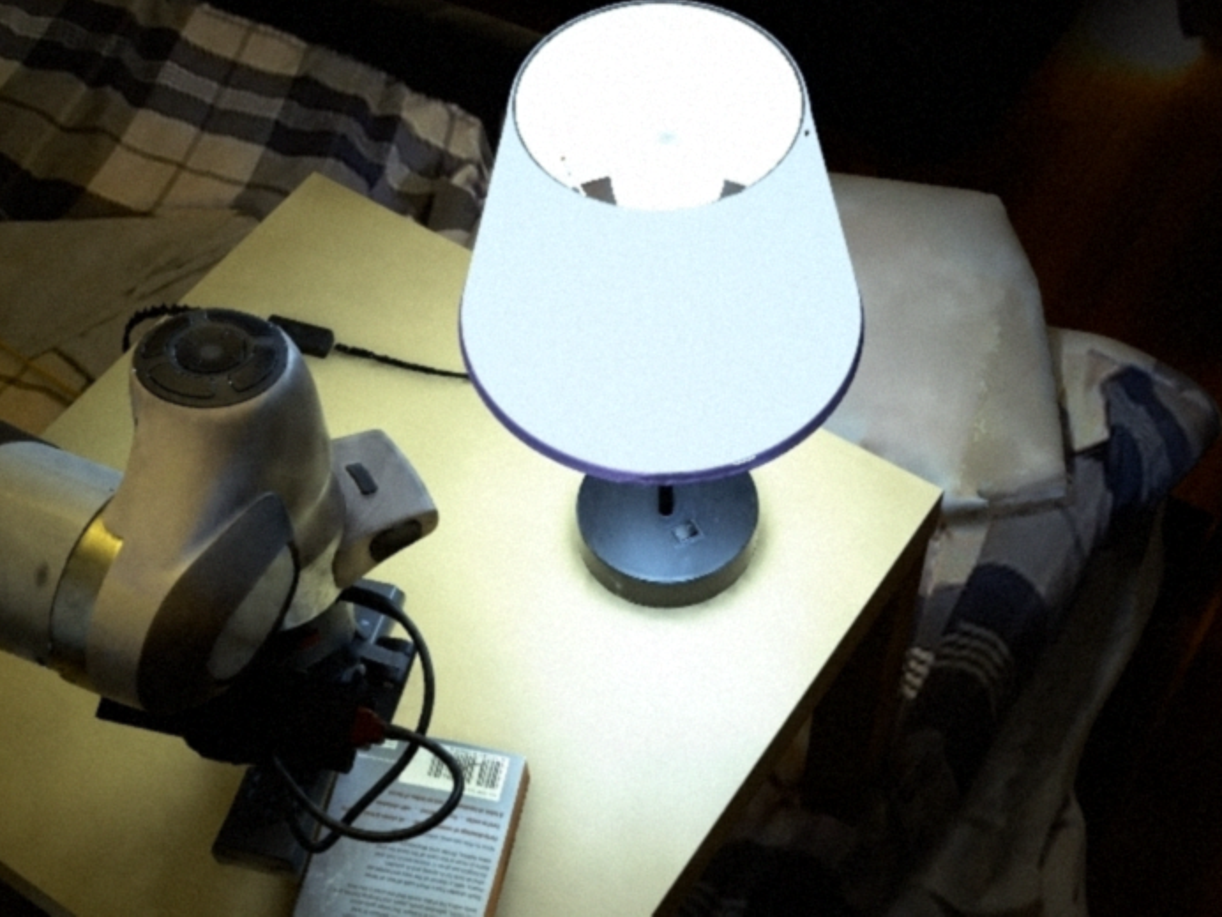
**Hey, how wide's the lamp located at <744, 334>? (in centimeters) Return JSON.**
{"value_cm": 21.7}

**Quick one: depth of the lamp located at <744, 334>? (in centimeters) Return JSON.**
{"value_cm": 96.5}

